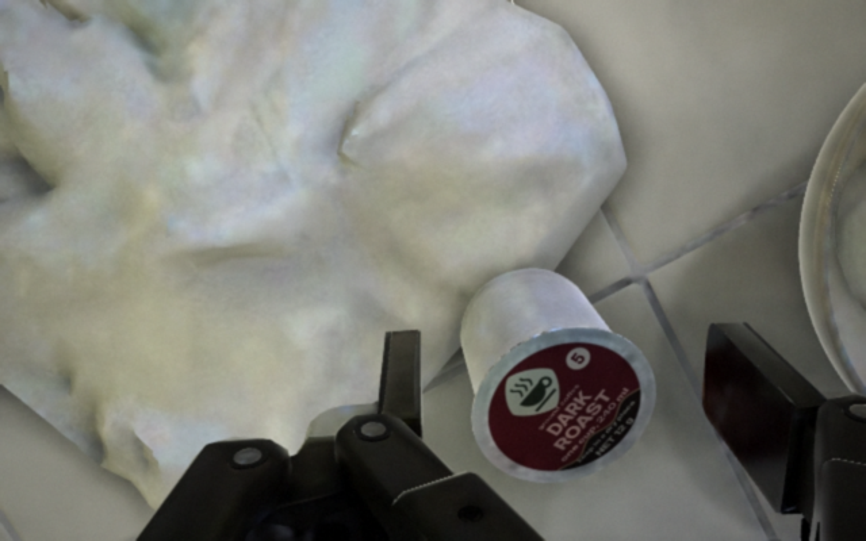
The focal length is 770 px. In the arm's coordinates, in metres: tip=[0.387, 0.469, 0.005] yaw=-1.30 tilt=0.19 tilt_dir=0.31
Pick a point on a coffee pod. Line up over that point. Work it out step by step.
Coffee pod: at (548, 410)
Spot straight below the gripper: (544, 335)
Gap right in the picture ≈ 0.001 m
Gap up in the picture ≈ -0.021 m
Picture right, in the arm's axes = (cos(yaw), sin(yaw)) = (cos(-1.30), sin(-1.30)) = (0.267, -0.964)
Picture up, in the arm's axes = (-sin(yaw), cos(yaw)) = (0.964, 0.267)
Move = gap right * picture right + gap up * picture up = 0.001 * (0.267, -0.964) + (-0.021) * (0.964, 0.267) = (-0.020, -0.007) m
Target = tip + move = (0.387, 0.469) + (-0.020, -0.007) = (0.367, 0.462) m
Length of the move = sqrt((-0.020)^2 + (-0.007)^2) = 0.021 m
Already lined up (within 0.02 m)? 0.021 >= 0.02, so no
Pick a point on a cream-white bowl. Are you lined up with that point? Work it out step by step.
Cream-white bowl: at (827, 180)
Spot straight below the gripper: (544, 335)
Gap right in the picture ≈ 0.066 m
Gap up in the picture ≈ 0.036 m
Picture right, in the arm's axes = (cos(yaw), sin(yaw)) = (cos(-1.30), sin(-1.30)) = (0.267, -0.964)
Picture up, in the arm's axes = (-sin(yaw), cos(yaw)) = (0.964, 0.267)
Move = gap right * picture right + gap up * picture up = 0.066 * (0.267, -0.964) + 0.036 * (0.964, 0.267) = (0.052, -0.054) m
Target = tip + move = (0.387, 0.469) + (0.052, -0.054) = (0.439, 0.415) m
Length of the move = sqrt(0.052^2 + (-0.054)^2) = 0.075 m
Lined up (within 0.02 m)? 0.075 >= 0.02, so no
